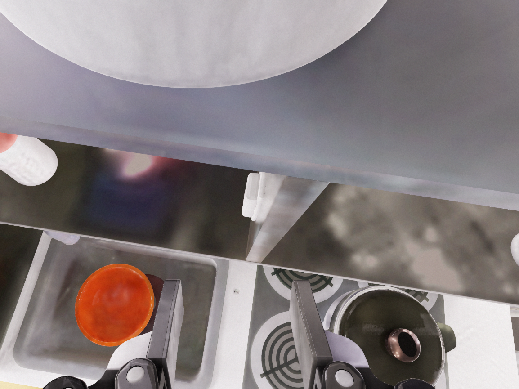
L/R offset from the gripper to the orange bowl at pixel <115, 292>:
left 18 cm
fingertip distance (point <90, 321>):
38 cm
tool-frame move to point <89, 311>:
left 21 cm / down 25 cm / forward 21 cm
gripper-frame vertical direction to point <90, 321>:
down
